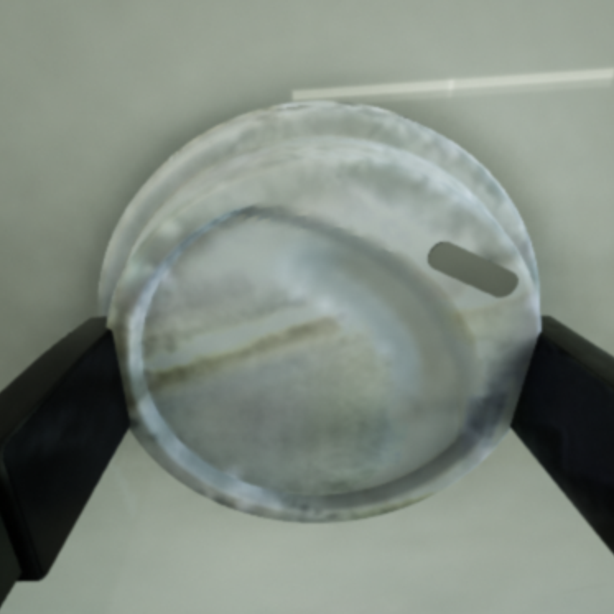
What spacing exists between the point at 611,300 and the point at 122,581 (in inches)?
7.74

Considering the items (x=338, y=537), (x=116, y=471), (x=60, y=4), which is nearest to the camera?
(x=60, y=4)

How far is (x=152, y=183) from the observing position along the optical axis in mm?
66

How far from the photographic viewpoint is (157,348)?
0.236 feet

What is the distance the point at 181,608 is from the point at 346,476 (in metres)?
0.138

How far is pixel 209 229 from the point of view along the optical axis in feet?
0.204

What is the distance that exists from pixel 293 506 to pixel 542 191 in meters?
0.088

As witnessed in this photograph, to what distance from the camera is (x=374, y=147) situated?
63 mm

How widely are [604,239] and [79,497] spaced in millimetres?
116

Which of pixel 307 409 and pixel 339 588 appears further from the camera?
pixel 339 588

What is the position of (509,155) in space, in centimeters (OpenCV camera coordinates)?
(4.1, -3.1, 8.1)

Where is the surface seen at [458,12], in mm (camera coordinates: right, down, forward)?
(26, -52, 67)

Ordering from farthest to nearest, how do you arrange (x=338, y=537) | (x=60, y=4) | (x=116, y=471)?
1. (x=338, y=537)
2. (x=116, y=471)
3. (x=60, y=4)

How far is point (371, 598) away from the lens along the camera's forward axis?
171 mm

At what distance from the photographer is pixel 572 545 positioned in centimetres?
15.6

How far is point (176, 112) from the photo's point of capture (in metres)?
0.072

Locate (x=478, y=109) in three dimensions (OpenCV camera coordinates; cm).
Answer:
(3.3, -3.9, 7.6)

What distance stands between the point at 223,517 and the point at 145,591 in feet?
0.204

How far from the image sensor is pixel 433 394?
0.265 feet

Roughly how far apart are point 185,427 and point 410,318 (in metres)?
0.051

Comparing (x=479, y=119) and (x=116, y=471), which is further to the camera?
(x=116, y=471)

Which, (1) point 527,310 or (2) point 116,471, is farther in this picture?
(2) point 116,471

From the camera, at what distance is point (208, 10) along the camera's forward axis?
0.064 meters
